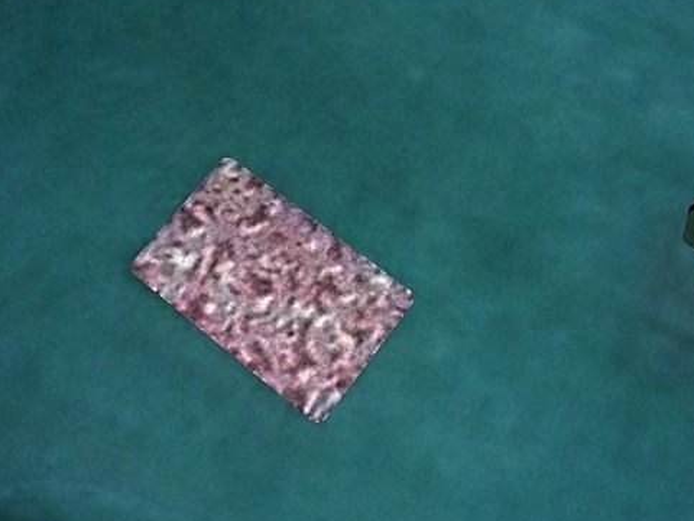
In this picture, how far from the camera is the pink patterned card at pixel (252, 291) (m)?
It's roughly 0.305 m from the lens.

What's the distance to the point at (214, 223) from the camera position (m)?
The camera is 0.312 m from the point at (214, 223).

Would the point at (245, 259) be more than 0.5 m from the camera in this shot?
No

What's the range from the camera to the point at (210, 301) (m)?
The camera is 0.303 m from the point at (210, 301).

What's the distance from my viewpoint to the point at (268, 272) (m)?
I'd estimate 0.308 m.

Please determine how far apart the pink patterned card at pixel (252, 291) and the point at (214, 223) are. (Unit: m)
It's about 0.028 m.

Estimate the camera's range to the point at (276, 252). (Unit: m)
About 0.310 m from the camera.

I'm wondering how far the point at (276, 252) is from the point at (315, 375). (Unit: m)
Just about 0.045 m.

